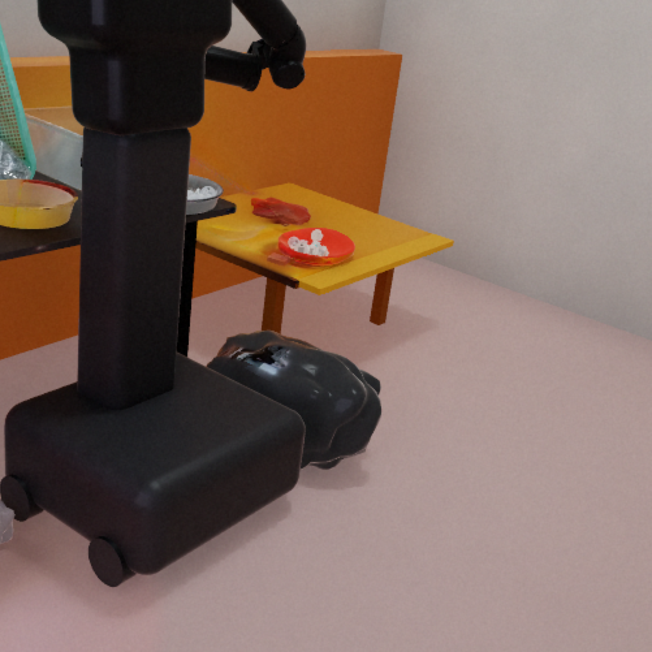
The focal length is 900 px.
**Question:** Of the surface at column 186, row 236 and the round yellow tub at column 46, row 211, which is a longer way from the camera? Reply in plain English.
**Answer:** Comparing the round yellow tub at column 46, row 211 and the surface at column 186, row 236, the more distant object is the surface at column 186, row 236.

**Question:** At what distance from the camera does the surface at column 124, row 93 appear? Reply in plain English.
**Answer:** The depth of the surface at column 124, row 93 is 5.2 feet.

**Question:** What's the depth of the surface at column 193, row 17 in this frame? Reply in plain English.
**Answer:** Measured from the camera, the surface at column 193, row 17 is 5.4 feet away.

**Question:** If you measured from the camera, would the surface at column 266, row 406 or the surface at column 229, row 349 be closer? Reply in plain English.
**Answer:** Of the surface at column 266, row 406 and the surface at column 229, row 349, the lower depth value goes to the surface at column 266, row 406.

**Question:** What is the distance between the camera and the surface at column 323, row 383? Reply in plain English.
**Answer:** The surface at column 323, row 383 has a depth from the camera of 7.0 feet.

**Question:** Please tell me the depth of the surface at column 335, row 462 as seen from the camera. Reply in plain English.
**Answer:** The surface at column 335, row 462 has a depth from the camera of 7.1 feet.

